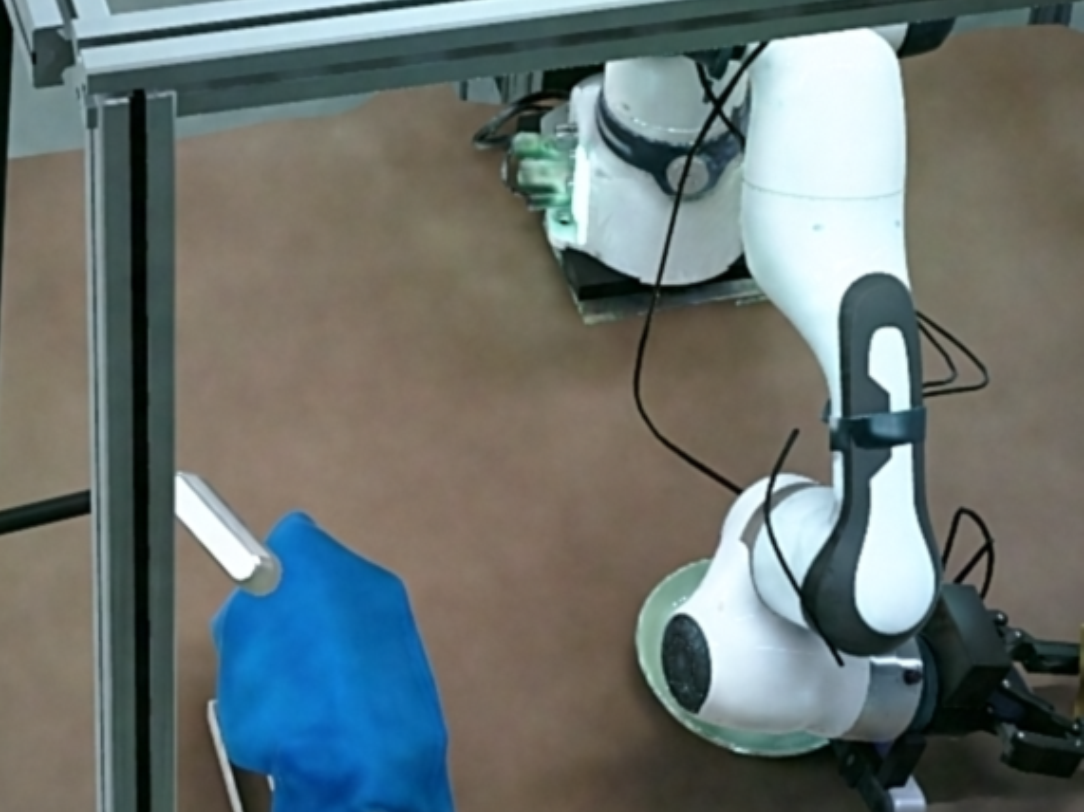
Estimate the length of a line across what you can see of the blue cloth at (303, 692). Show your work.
Physical size: about 15.8 cm
Edge pixels: (216, 701), (434, 680)
Size in pixels = sqrt((434 - 216)^2 + (701 - 680)^2) = 219 px
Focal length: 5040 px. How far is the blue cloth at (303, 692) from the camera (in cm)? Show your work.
Distance = focal length * physical size / size in pixels = 5040 * 15.8 / 219 = 363.6 cm
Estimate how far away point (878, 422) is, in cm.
339.6
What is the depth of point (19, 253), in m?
4.03
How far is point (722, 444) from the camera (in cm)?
390.9
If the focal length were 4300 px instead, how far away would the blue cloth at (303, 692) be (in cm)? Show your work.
Distance = focal length * physical size / size in pixels = 4300 * 15.8 / 219 = 310.2 cm
